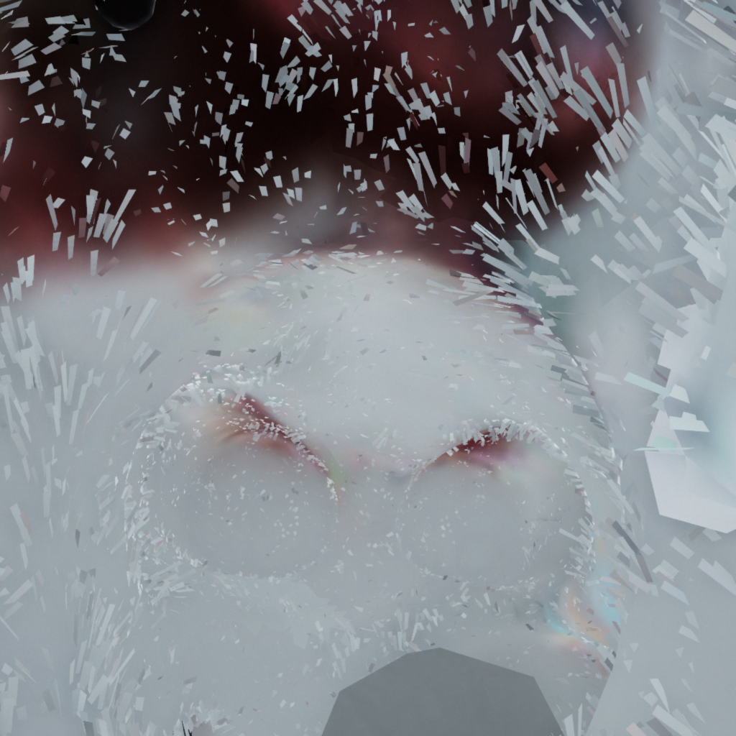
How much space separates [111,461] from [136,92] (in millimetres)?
44

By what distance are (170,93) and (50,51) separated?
0.013 meters

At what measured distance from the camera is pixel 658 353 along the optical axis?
6.7 centimetres

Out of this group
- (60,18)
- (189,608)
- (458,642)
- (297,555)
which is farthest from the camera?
(297,555)

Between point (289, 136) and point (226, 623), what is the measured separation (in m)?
0.081

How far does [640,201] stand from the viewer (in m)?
0.068

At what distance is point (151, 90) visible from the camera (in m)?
0.082

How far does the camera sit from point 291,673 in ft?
0.461

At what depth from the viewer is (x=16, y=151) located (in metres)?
0.079

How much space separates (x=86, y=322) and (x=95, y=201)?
0.048 ft

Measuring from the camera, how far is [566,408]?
107 millimetres

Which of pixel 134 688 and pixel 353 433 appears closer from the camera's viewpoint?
pixel 134 688

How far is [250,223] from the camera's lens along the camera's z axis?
92mm

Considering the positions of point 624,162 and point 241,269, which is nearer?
point 624,162

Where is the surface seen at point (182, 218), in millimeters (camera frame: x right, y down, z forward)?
(-22, -18, 91)

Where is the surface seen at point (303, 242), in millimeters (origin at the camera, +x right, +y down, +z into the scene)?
(-8, -16, 95)

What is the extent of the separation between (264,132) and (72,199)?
0.023m

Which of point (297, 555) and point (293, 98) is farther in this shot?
point (297, 555)

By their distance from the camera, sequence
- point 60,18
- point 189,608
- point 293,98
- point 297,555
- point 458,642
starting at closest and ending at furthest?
point 60,18, point 293,98, point 189,608, point 458,642, point 297,555

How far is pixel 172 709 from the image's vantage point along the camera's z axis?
116mm

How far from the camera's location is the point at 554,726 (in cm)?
10.5

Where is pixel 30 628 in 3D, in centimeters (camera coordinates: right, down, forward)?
(-3.3, 2.6, 7.6)

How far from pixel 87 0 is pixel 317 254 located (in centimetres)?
3.9
